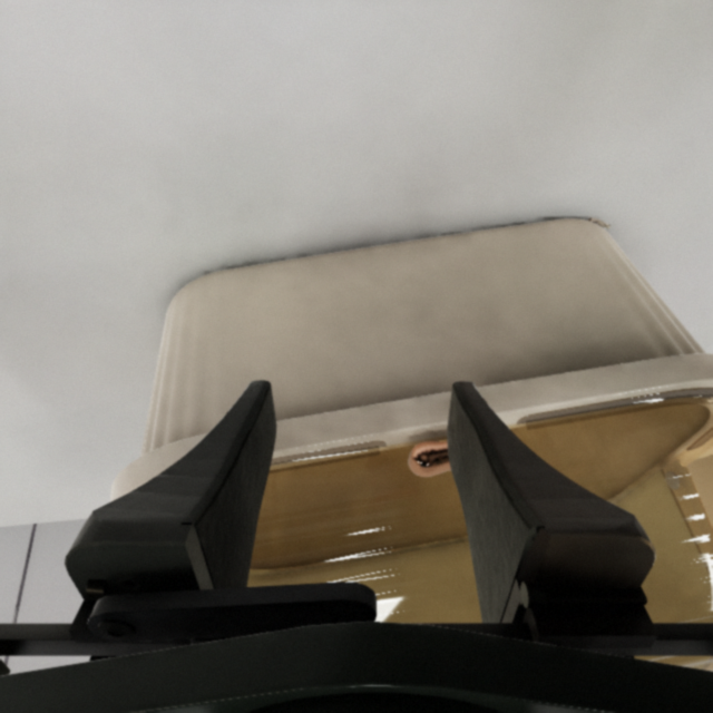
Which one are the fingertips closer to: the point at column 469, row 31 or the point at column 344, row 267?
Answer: the point at column 344, row 267
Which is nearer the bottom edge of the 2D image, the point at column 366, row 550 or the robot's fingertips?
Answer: the point at column 366, row 550
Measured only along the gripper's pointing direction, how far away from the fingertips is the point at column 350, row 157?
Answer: 141 millimetres
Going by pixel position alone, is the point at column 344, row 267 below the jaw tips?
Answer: no
